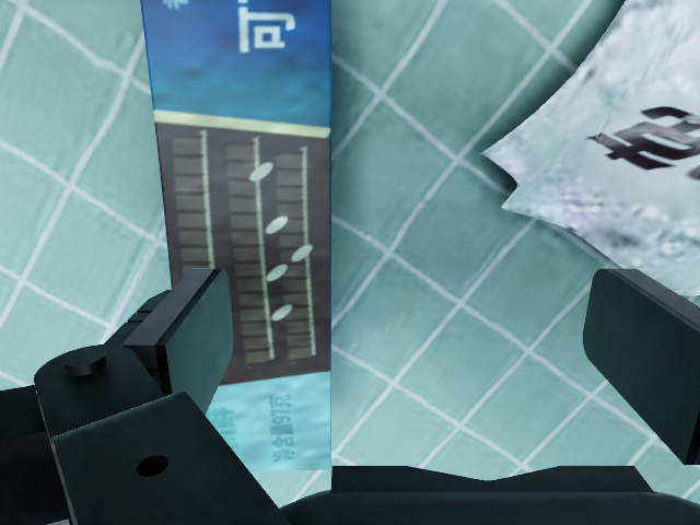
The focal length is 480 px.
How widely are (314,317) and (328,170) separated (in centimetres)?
4.7

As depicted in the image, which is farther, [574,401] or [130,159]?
[574,401]

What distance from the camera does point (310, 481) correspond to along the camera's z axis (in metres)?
0.229

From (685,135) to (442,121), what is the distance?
3.06 inches

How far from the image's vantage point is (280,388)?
0.158 meters

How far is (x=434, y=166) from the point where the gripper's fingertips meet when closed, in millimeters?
83

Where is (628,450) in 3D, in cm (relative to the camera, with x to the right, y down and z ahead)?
(12.9, 8.7, 22.2)

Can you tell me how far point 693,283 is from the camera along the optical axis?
17.8cm

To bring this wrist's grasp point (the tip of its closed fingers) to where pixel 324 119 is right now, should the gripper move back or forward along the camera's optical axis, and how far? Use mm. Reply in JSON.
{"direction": "forward", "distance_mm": 21}

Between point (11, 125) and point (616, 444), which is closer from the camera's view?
point (11, 125)

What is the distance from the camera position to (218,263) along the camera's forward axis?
143 millimetres

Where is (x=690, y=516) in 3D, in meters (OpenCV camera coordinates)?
(0.030, 0.022, 0.042)

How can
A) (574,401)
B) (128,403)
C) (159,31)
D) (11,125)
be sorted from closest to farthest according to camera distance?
1. (128,403)
2. (159,31)
3. (11,125)
4. (574,401)

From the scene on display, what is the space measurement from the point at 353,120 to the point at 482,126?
47 millimetres

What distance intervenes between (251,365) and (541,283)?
12.0 centimetres

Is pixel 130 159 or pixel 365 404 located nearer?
pixel 130 159

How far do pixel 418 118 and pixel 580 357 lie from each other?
123 millimetres

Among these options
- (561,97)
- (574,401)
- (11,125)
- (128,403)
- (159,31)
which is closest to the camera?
(128,403)

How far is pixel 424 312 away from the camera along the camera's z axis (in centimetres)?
20.1

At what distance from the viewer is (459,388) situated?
212 mm

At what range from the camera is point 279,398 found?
0.159m

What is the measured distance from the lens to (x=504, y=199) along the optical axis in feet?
0.607

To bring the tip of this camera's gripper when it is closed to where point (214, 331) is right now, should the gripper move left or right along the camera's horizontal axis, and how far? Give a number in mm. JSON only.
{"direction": "left", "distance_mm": 41}

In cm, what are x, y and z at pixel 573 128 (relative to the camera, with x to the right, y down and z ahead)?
(7.3, -4.4, 15.7)

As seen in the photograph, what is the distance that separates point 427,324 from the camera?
202 millimetres

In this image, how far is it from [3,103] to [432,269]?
16.9 centimetres

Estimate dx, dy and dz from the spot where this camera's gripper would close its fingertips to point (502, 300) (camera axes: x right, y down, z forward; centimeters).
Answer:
(4.9, 0.7, 8.5)
